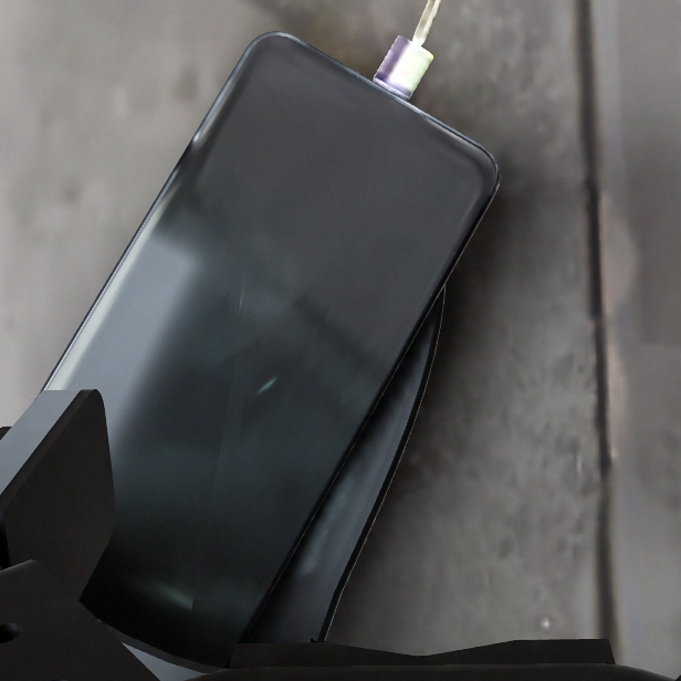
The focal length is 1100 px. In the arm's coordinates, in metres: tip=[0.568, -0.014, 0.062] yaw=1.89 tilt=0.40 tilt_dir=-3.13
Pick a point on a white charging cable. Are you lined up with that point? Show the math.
White charging cable: pixel (399, 64)
Spot straight below the gripper: (363, 411)
Offset right in the picture ≈ 0.011 m
Offset up in the picture ≈ 0.086 m
Picture right, in the arm's axes = (cos(yaw), sin(yaw)) = (cos(1.89), sin(1.89)) = (-0.314, 0.949)
Picture up, in the arm's axes = (-sin(yaw), cos(yaw)) = (-0.949, -0.314)
Move = offset right × picture right + offset up × picture up = 0.011 × (-0.314, 0.949) + 0.086 × (-0.949, -0.314) = (-0.085, -0.017) m
New position = tip + move = (0.568, -0.014) + (-0.085, -0.017) = (0.483, -0.031) m
Distance to move = √((-0.085)² + (-0.017)²) = 0.087 m
Lined up (within 0.02 m)? 0.087 ≥ 0.02, so no
